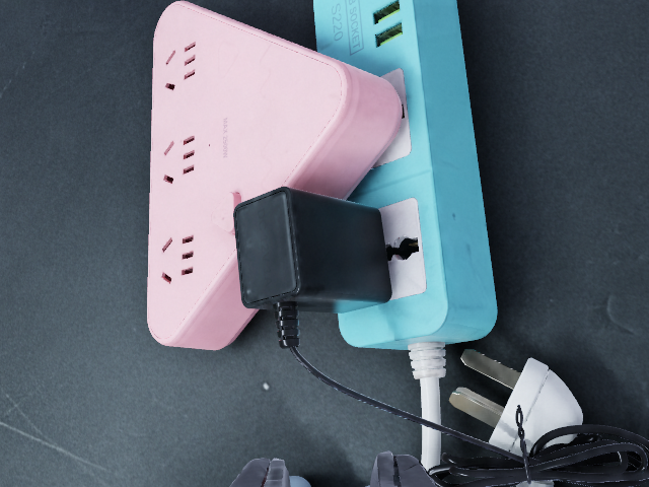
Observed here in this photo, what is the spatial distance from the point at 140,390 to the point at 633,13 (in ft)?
0.850

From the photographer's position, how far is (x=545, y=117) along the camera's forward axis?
28.8 cm

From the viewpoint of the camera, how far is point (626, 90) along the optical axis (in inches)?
10.99

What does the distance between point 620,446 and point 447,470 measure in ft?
0.176

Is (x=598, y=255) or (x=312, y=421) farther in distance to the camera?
(x=312, y=421)

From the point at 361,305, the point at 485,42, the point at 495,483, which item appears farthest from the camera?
the point at 485,42

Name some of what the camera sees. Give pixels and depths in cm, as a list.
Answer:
- black plug (334, 251): 23.5 cm
- pink triangular socket (241, 121): 27.6 cm

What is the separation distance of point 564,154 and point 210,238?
5.51 inches

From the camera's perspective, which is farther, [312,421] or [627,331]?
[312,421]

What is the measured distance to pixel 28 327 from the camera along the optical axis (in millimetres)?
360

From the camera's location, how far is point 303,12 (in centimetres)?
33.9

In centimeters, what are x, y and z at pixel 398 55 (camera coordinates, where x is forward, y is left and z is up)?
(26.8, -2.7, 6.9)

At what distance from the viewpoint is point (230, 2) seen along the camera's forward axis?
0.356 meters

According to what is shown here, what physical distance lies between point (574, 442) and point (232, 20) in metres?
0.201

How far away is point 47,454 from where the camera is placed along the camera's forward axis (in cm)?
34.1

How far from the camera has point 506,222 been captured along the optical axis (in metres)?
0.285

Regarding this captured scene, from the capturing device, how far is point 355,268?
0.241 meters

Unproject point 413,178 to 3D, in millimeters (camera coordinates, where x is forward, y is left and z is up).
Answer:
(256, -31, 23)
